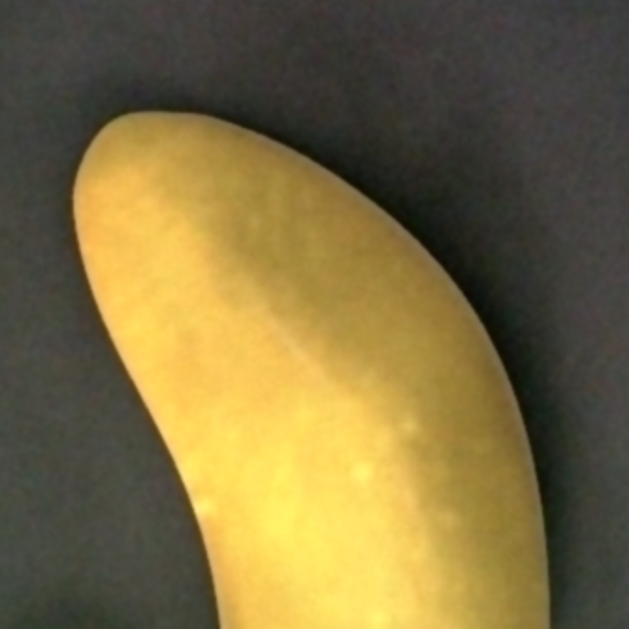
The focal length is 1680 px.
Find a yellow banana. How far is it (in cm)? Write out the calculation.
Position in the image: (247, 285)
Opposite edges: (164, 437), (478, 317)
Size in pixels = √((478 − 164)² + (437 − 317)²) = 336 px
Actual size ≈ 2.7 cm
Distance from the camera = focal length × actual size / size in pixels = 1680 × 2.7 / 336 = 13.5 cm
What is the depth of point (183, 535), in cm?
16.2
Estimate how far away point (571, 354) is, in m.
0.157
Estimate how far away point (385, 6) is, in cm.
14.6
